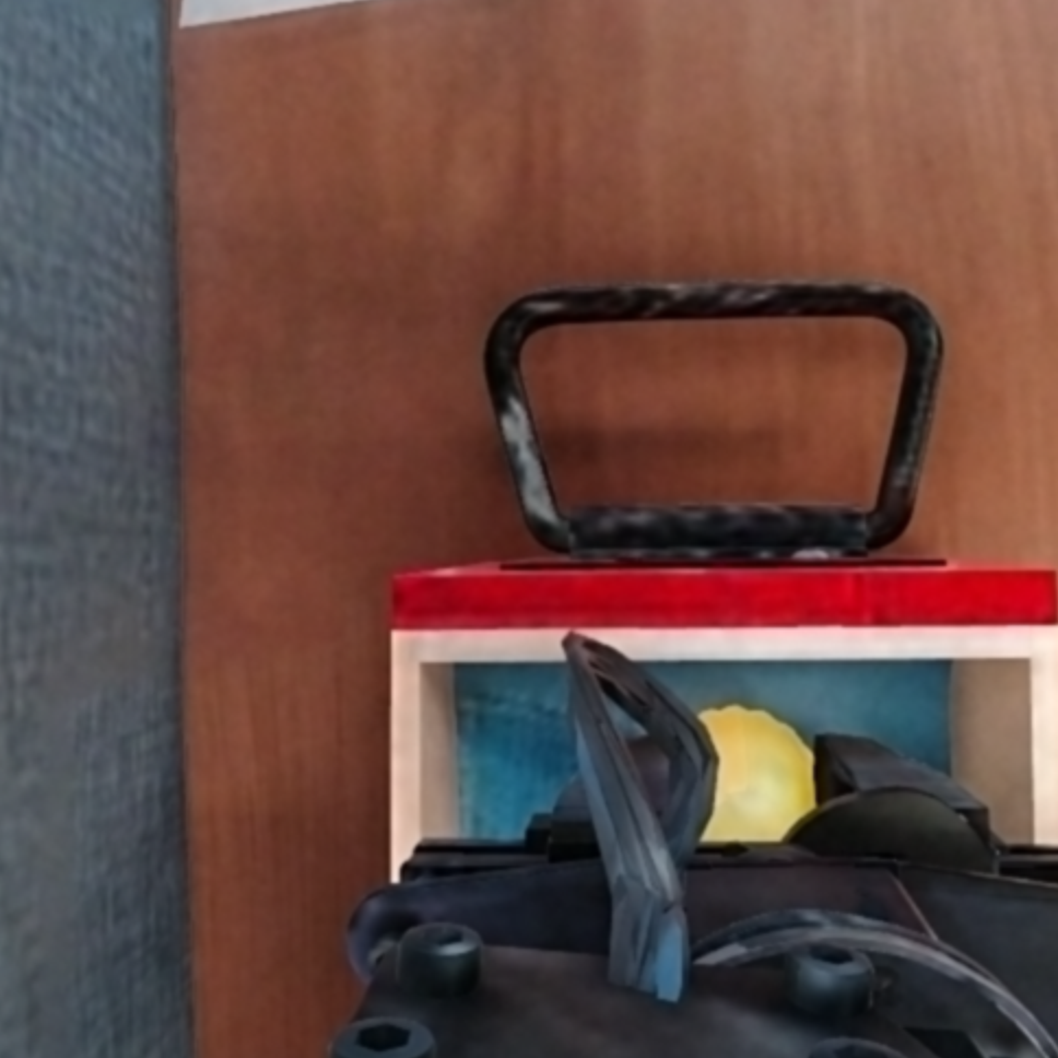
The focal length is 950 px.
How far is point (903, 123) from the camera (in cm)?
24.4
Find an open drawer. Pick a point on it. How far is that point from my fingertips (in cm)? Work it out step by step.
Where the fingertips would meet: at (740, 799), depth: about 17.8 cm
Open drawer: at (694, 589), depth: about 15.7 cm
Ahead = object depth - fingertip depth = 15.7 - 17.8 = -2.1 cm
Right of the fingertips: about -0.9 cm
Down from the fingertips: about -4.1 cm
Distance = sqrt(ahead^2 + right^2 + down^2) = sqrt((-2.1)^2 + (-0.9)^2 + (-4.1)^2) = 4.7 cm
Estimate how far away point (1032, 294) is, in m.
0.242
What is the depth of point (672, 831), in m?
0.089
